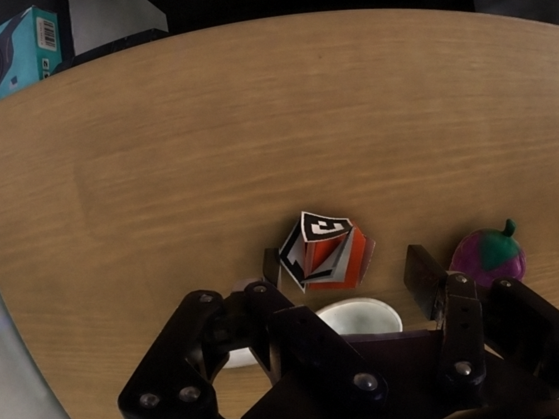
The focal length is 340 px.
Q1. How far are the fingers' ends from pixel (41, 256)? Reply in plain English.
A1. About 20.4 cm straight-line.

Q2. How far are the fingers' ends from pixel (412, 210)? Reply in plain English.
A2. About 6.0 cm straight-line.

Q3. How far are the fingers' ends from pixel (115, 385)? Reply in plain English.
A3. About 21.7 cm straight-line.

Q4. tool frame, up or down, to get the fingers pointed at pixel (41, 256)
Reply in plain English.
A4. Shift down.

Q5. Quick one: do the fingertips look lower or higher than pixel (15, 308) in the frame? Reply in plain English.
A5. The fingertips are higher in the frame.

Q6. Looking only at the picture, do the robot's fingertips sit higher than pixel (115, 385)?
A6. Yes.

